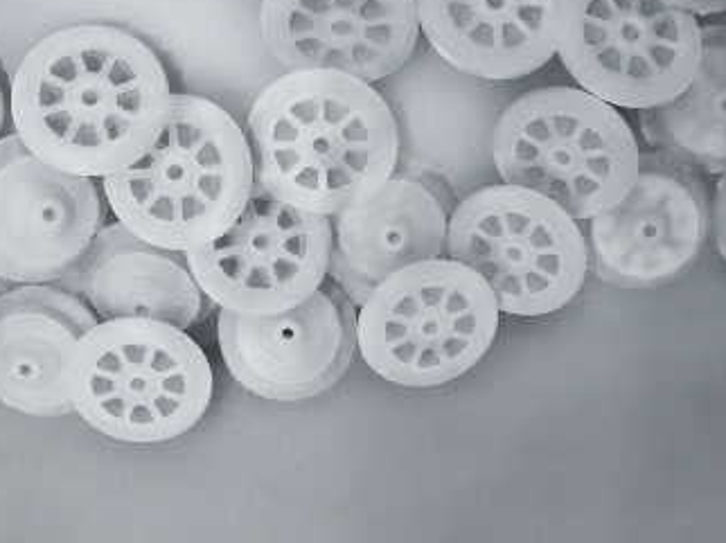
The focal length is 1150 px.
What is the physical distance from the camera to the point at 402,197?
8.75 inches

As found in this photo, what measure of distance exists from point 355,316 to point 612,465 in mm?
59

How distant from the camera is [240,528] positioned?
229 mm

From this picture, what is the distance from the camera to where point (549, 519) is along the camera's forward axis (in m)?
0.217

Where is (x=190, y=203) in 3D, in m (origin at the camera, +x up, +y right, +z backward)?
(0.013, -0.032, -0.215)

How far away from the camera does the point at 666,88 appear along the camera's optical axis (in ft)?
0.672

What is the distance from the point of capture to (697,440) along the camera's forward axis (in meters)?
0.220

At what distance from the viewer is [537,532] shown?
0.710 ft

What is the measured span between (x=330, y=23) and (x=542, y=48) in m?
0.038

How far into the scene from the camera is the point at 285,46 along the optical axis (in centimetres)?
21.0

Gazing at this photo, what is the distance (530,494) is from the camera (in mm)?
221

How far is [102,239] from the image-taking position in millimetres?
224

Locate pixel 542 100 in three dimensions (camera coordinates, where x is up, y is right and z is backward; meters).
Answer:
(0.031, 0.033, -0.211)

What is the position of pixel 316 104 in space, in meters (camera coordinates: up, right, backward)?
(0.030, -0.008, -0.210)
